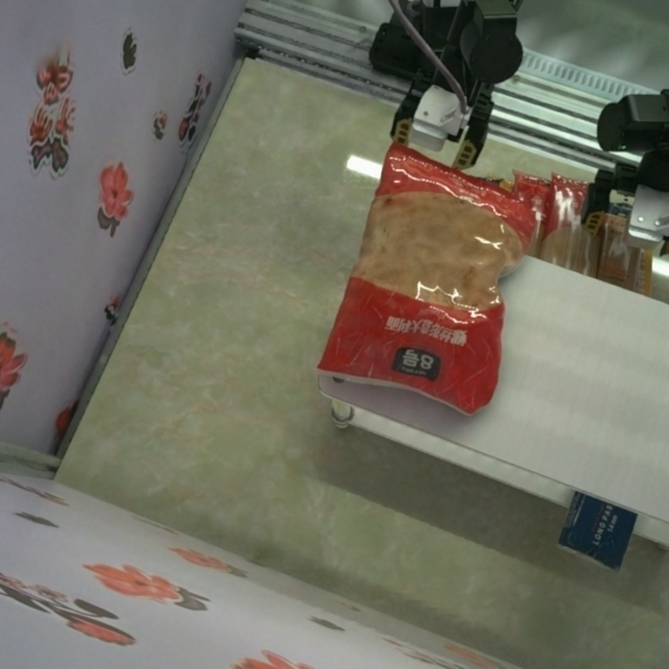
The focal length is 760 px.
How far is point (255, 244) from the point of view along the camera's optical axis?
3.656ft

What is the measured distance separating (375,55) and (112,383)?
0.634m

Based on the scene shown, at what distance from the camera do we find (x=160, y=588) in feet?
1.756

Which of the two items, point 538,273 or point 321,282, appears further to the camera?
point 321,282

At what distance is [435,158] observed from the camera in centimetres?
115.0

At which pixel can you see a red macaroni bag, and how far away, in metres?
(430, 247), 0.694 metres

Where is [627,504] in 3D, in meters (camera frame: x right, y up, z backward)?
(0.267, -0.155, -0.688)

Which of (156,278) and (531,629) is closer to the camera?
(531,629)

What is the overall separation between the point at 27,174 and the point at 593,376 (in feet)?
1.978

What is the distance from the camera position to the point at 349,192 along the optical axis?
1.136m

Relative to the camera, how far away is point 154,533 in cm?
87.0

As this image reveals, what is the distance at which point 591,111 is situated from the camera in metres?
1.173

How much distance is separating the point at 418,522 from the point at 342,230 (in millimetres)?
432

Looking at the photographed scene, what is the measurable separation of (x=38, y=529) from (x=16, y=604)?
252 millimetres

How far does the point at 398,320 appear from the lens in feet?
2.214

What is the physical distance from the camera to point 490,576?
996 millimetres

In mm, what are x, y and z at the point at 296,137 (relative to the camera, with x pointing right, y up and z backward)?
(-58, 302, -1158)

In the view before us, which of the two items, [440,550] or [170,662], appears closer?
[170,662]
